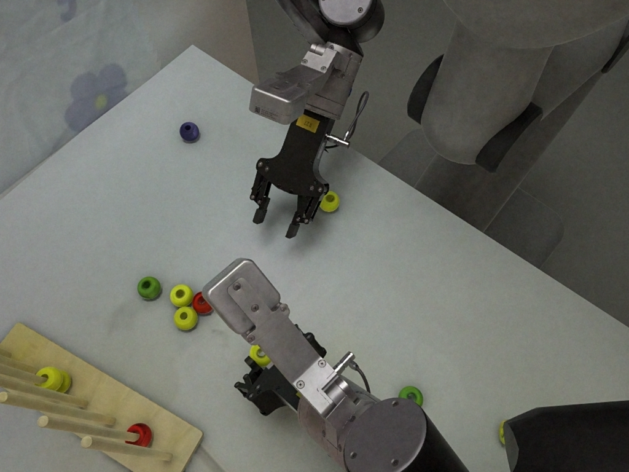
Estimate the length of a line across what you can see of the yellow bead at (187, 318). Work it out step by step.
Physical size ≈ 2.8 cm
Edge pixels: (173, 318), (197, 318)
Apparent size = 197 - 173 = 24 px
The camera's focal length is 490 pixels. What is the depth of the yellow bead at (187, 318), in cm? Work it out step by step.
Depth = focal length * physical size / apparent size = 490 * 2.8 / 24 = 57.2 cm
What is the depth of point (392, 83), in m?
1.729
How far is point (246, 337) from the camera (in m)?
0.340
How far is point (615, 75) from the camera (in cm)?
173.0
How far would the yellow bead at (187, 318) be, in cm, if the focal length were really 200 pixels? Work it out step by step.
Depth = focal length * physical size / apparent size = 200 * 2.8 / 24 = 23.3 cm
